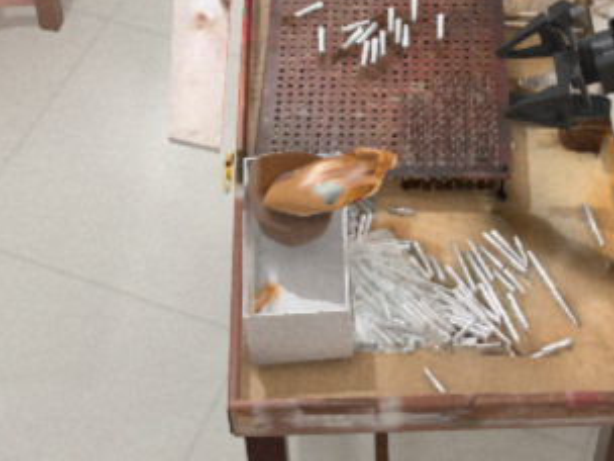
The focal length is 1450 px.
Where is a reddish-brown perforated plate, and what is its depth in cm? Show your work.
Location: (469, 110)
Edge pixels: (265, 58), (506, 81)
Span in pixels = sqrt((506 - 265)^2 + (81 - 58)^2) = 242 px
True span ≈ 32.6 cm
Distance = focal length * true span / span in pixels = 1450 * 32.6 / 242 = 195.3 cm
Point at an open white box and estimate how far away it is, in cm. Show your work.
Location: (295, 195)
Edge pixels: (320, 153), (320, 359)
Span in pixels = 359 - 153 = 206 px
True span ≈ 23.8 cm
Distance = focal length * true span / span in pixels = 1450 * 23.8 / 206 = 167.5 cm
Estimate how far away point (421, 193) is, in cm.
187.0
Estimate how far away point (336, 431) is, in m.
1.652
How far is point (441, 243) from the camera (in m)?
1.814
